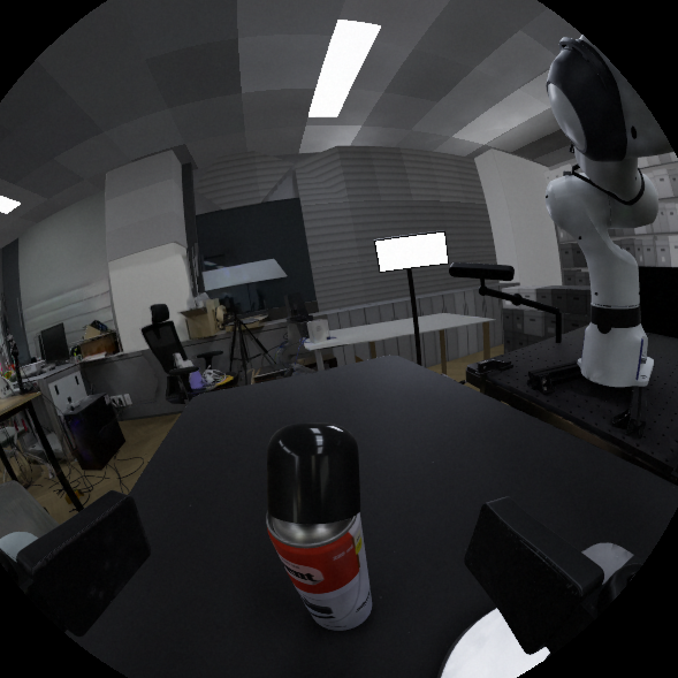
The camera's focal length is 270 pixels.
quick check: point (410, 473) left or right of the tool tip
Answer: right
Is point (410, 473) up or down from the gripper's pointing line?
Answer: down
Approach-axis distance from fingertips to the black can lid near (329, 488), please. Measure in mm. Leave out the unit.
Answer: 54
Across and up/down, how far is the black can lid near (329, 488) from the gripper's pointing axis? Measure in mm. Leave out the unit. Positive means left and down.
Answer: (-8, 20)
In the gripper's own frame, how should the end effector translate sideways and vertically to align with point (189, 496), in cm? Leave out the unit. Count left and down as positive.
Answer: (19.3, 18.1)
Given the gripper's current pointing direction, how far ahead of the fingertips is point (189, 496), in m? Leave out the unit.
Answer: 0.266
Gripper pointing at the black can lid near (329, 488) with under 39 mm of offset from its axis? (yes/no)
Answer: yes
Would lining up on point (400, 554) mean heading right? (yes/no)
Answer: yes
